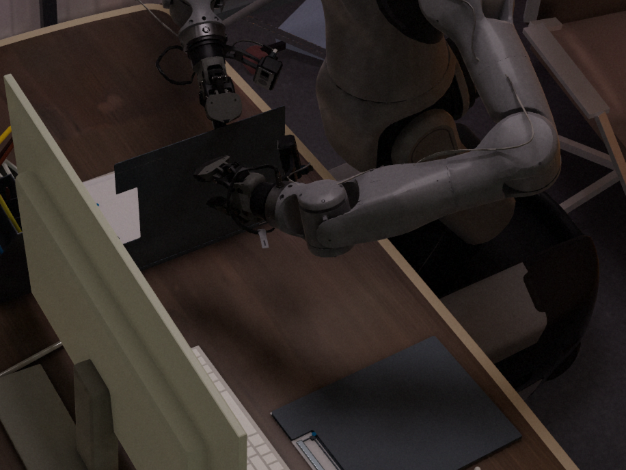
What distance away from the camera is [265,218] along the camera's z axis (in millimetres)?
2456

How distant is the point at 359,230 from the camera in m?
2.36

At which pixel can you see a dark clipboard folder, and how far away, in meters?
(352,432), 2.528 meters

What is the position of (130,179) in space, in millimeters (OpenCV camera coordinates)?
(-297, -90, 2596)

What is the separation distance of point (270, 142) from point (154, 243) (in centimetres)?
26.4

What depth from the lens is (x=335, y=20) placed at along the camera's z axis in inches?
107.27

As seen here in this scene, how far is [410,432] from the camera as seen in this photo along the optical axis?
2537mm

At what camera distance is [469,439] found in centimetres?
253.8

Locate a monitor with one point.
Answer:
(128,354)

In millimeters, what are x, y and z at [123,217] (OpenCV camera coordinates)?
(-335, -30, 2809)

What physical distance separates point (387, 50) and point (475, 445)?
0.68 meters

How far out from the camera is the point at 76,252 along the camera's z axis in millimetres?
2238

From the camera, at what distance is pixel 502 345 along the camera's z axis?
10.549 ft

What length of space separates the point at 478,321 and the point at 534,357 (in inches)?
6.41

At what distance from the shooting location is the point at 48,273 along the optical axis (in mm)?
2357

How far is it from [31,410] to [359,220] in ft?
1.99

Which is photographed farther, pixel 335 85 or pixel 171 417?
pixel 335 85

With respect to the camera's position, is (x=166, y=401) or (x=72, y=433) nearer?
(x=166, y=401)

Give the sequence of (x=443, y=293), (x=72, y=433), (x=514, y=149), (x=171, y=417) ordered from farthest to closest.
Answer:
(x=443, y=293) → (x=72, y=433) → (x=514, y=149) → (x=171, y=417)
